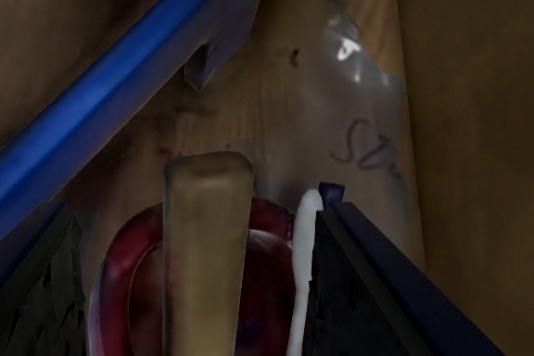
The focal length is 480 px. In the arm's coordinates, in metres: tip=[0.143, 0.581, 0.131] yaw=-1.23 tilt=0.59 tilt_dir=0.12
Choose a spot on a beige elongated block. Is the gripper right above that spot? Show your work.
Beige elongated block: pixel (198, 209)
Spot straight below the gripper: (170, 295)
Gap right in the image ≈ 0.004 m
Gap up in the image ≈ 0.019 m
Image right, in the arm's axes = (cos(yaw), sin(yaw)) = (cos(-1.23), sin(-1.23)) = (0.334, -0.942)
Image up, in the arm's axes = (-sin(yaw), cos(yaw)) = (0.942, 0.334)
Move = gap right × image right + gap up × image up = 0.004 × (0.334, -0.942) + 0.019 × (0.942, 0.334) = (0.019, 0.003) m
Goal = tip + move = (0.143, 0.581) + (0.019, 0.003) = (0.162, 0.584) m
Distance to move = √(0.019² + 0.003²) = 0.019 m
Lined up (within 0.02 m)? 0.019 < 0.02, so yes
